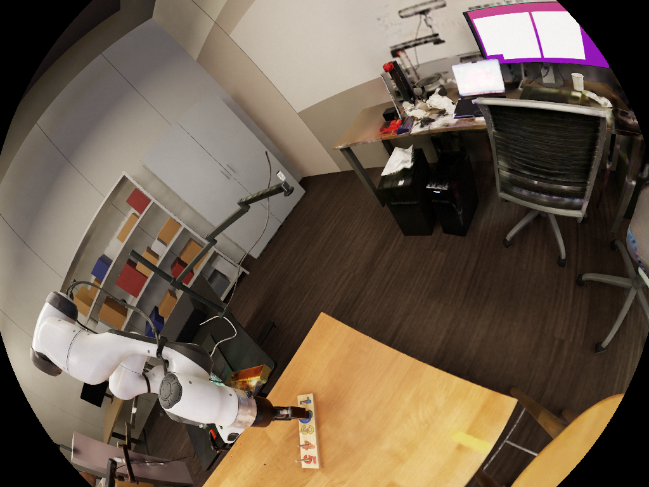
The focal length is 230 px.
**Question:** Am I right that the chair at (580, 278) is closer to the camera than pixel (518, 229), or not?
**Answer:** Yes

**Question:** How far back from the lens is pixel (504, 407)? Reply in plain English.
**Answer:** The distance between the lens and pixel (504, 407) is 27.3 centimeters.

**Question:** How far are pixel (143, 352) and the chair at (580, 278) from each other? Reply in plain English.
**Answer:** A string stretched from pixel (143, 352) to the chair at (580, 278) would measure 175.5 centimeters.

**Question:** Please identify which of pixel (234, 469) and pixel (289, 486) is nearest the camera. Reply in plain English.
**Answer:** Of pixel (234, 469) and pixel (289, 486), nearest the camera position is pixel (289, 486).

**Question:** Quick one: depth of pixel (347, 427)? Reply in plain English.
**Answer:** The camera depth at pixel (347, 427) is 43.3 centimeters.

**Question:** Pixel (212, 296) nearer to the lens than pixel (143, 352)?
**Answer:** No

